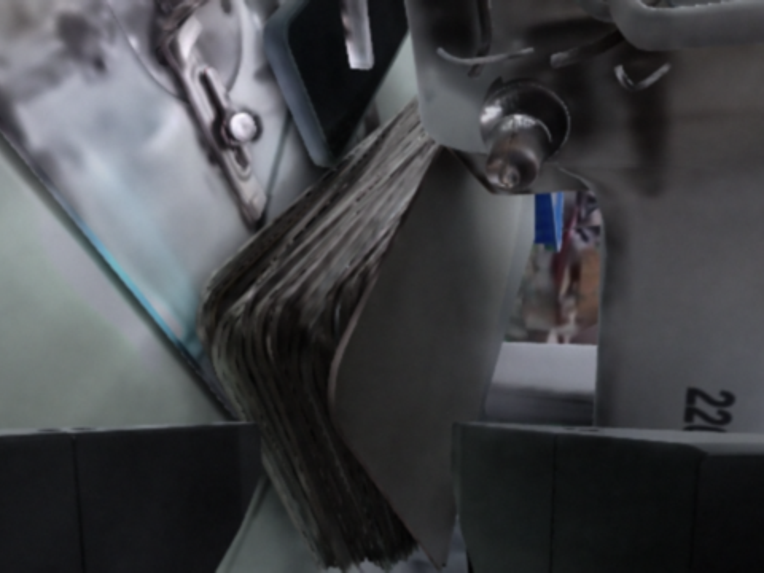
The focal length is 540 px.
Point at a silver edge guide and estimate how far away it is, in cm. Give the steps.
Location: (233, 134)
Endpoints: (178, 9), (264, 204)
Span in the image = √((264 - 178)² + (204 - 9)²) = 213 px
Actual span ≈ 7.7 cm
Distance = focal length · actual span / span in the image = 540 · 7.7 / 213 = 19.5 cm
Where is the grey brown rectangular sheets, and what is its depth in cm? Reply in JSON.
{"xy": [448, 315], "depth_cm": 20.5}
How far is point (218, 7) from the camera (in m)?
0.205
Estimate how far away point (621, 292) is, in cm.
16.9
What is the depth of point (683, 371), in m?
0.185
